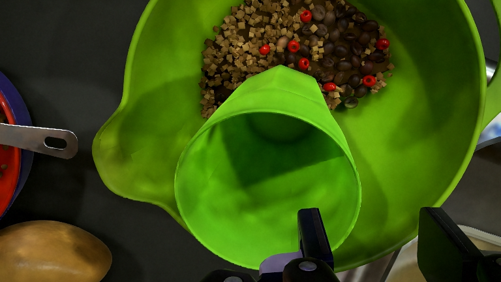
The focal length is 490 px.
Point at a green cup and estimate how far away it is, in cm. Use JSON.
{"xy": [300, 163], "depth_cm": 30.8}
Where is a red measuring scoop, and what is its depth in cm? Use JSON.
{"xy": [31, 141], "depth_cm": 30.2}
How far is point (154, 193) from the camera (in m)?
0.276
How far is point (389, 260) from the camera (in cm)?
37.3
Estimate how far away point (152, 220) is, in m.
0.373
